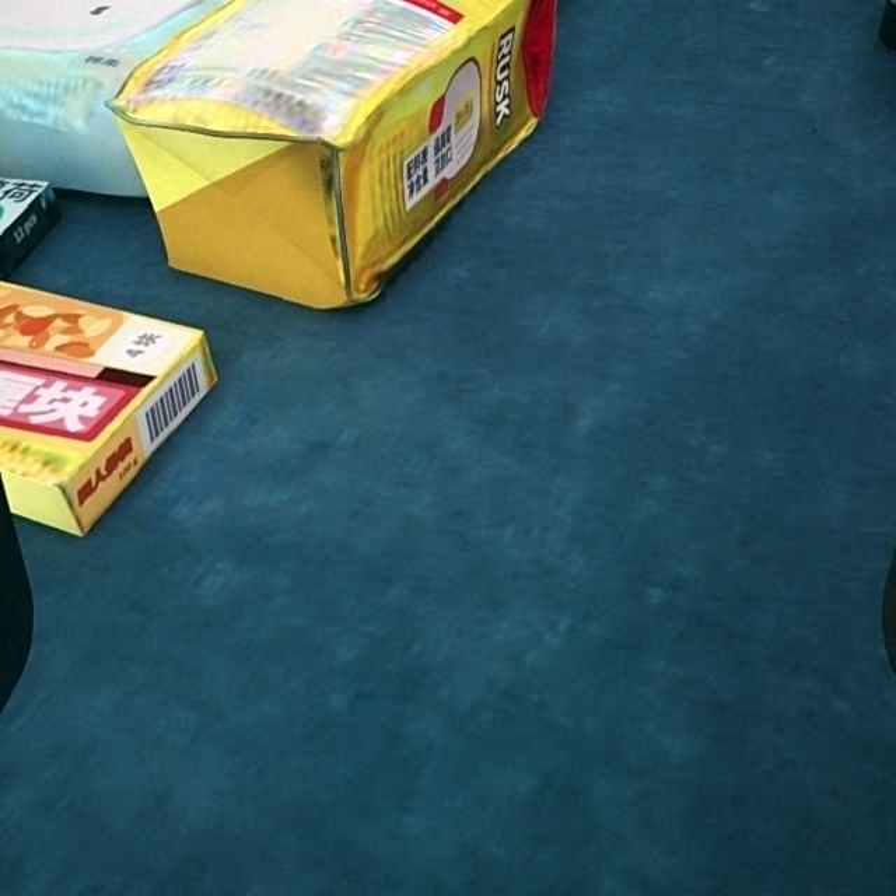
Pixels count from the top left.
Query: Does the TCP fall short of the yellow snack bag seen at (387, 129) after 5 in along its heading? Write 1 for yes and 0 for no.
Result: 1
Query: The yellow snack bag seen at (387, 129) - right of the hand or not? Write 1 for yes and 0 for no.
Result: 0
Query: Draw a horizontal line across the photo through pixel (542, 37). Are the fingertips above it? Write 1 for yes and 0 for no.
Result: 0
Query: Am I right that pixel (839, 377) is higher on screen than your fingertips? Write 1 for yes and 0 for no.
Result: 1
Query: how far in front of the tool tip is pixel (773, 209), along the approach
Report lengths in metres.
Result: 0.329 m
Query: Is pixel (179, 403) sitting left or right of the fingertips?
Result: left
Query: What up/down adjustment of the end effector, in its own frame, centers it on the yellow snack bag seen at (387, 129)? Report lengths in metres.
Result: 0.036 m down
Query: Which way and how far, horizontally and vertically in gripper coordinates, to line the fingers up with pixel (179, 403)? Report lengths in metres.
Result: 0.087 m to the left, 0.108 m down
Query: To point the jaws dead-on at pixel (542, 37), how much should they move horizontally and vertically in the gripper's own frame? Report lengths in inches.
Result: 1.6 in to the right, 0.9 in down
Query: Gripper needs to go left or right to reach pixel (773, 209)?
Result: right
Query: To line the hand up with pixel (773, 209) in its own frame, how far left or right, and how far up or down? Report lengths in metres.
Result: 0.127 m to the right, 0.076 m down
